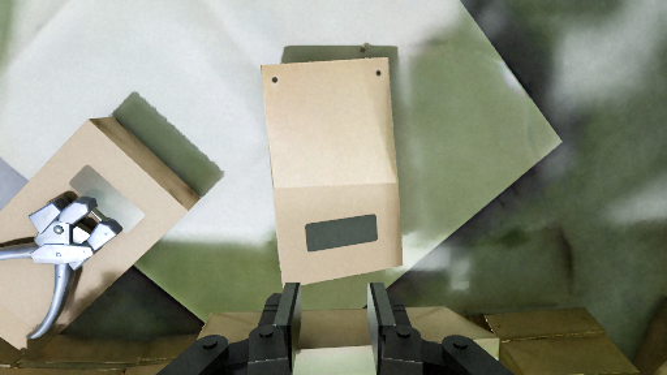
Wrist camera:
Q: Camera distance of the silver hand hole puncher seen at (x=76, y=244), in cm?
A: 41.9 cm
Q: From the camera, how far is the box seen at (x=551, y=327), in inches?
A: 19.1 in
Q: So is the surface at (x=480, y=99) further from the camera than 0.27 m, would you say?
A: yes
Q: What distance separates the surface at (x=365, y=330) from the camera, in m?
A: 0.194 m
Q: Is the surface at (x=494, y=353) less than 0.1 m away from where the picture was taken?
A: no
